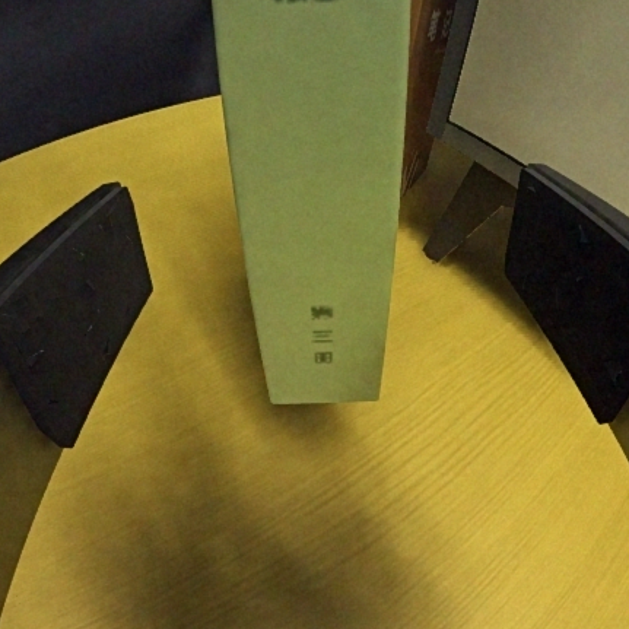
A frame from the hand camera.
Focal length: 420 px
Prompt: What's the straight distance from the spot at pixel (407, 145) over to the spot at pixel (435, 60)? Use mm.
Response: 86

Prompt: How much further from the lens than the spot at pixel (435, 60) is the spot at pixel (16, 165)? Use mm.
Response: 126

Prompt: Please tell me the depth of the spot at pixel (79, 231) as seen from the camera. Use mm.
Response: 57

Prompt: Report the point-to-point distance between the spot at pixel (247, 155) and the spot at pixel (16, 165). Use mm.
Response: 551

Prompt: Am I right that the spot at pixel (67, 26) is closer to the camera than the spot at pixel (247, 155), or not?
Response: no

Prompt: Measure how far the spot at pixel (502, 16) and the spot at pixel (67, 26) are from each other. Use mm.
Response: 1060

